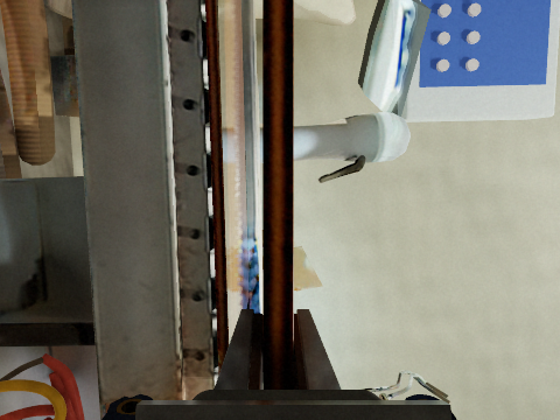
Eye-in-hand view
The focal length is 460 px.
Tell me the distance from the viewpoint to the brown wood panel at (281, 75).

13.5 centimeters

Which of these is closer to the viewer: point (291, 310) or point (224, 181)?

Point (291, 310)

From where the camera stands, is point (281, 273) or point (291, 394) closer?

Point (291, 394)

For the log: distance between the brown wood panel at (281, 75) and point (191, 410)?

11.1 centimeters

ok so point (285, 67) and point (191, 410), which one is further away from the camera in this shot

Point (285, 67)

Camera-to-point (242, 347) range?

13.5 centimeters

